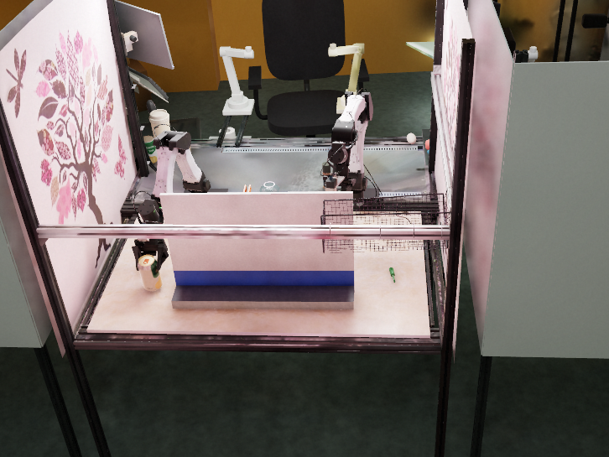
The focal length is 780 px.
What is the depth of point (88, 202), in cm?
274.8
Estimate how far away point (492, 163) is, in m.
2.154
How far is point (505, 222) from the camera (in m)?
2.094
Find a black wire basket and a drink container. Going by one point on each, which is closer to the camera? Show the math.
Black wire basket: pixel (444, 210), depth ≈ 230.6 cm
Drink container: pixel (154, 280), depth ≈ 264.0 cm
Compare the depths: 230.6 < 264.0
Closer to the camera: black wire basket
